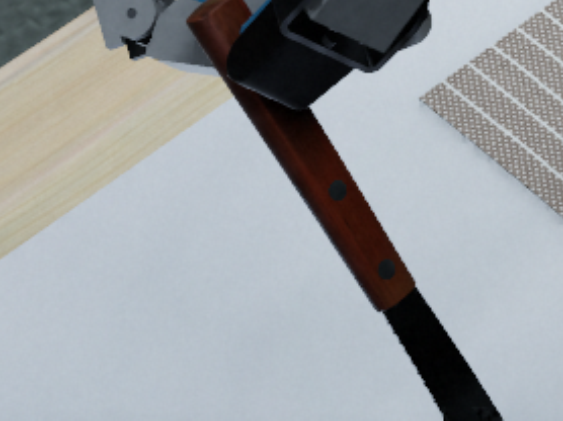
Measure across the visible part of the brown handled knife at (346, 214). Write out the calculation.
Physical size ≈ 1.5 cm
Edge pixels: (322, 230), (366, 202)
Apparent size = √((366 - 322)² + (230 - 202)²) = 52 px
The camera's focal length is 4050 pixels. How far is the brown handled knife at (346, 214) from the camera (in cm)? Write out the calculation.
Distance from the camera = focal length × physical size / apparent size = 4050 × 1.5 / 52 = 116.8 cm
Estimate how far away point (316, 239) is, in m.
1.458
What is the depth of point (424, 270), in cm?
144.6
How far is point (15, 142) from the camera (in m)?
1.524
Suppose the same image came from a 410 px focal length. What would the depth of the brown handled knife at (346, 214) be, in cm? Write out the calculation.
Distance from the camera = focal length × physical size / apparent size = 410 × 1.5 / 52 = 11.8 cm
